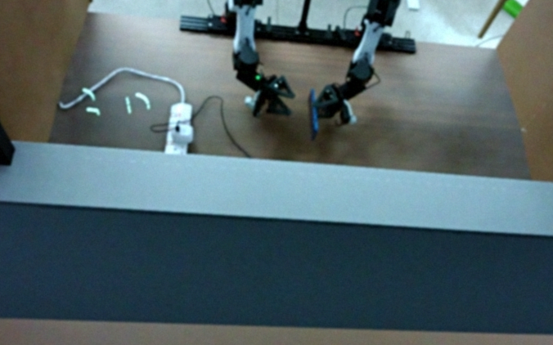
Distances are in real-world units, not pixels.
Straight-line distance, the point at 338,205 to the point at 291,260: 31cm.
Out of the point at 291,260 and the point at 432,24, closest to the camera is the point at 291,260.
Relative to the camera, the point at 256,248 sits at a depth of 155cm.
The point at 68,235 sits 149cm from the camera.
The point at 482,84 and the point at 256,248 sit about 116cm from each other.
